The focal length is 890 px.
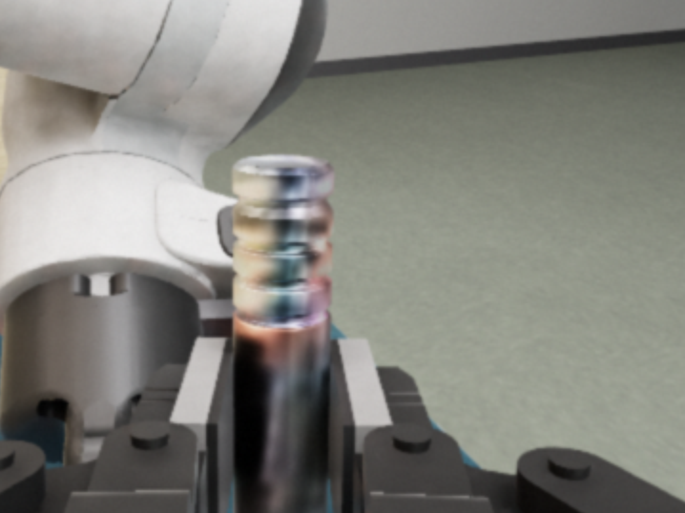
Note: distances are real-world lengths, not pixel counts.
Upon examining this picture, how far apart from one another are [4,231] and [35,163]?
28mm

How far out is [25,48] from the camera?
28.3cm

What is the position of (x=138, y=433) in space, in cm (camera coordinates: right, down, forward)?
(-2.6, 2.2, 11.1)

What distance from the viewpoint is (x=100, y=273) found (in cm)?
31.5

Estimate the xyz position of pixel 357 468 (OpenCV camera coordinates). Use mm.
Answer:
(2, 28, 119)

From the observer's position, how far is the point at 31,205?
0.32 m

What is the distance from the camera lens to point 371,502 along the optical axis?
91 mm

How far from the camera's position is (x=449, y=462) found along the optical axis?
0.11 m

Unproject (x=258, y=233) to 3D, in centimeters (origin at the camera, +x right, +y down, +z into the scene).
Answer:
(-1.3, -0.4, 13.7)

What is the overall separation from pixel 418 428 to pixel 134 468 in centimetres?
3.6

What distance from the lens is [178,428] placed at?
0.12 metres

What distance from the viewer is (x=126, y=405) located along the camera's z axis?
288 mm

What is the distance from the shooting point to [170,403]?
0.14m

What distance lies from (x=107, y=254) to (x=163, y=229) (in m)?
0.02

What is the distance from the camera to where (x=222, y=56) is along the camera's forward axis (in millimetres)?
303
